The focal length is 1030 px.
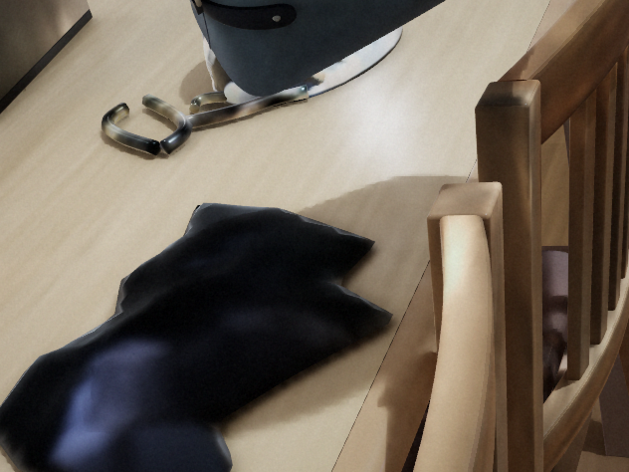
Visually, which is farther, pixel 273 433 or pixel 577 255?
pixel 577 255

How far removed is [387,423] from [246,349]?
0.101 meters

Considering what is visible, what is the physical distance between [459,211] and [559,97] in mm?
174

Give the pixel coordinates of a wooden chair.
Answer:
[462,288]

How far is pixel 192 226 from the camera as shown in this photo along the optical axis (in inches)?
29.36

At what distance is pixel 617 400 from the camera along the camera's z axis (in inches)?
56.39

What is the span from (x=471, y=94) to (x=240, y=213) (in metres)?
0.232

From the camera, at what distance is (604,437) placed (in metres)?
1.481

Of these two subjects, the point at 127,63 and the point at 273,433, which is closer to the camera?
the point at 273,433

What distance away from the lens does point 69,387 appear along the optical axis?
0.608 meters

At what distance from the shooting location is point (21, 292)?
0.755 metres

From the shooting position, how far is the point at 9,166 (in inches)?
37.55

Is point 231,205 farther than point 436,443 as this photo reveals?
Yes

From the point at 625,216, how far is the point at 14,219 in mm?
521

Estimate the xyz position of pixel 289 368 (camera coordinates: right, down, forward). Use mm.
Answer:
(-15, 76, 591)

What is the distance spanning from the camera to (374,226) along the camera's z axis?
709 millimetres

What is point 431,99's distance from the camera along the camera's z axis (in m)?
0.852

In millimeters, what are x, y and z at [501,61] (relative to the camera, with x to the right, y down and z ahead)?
(159, -149, 879)
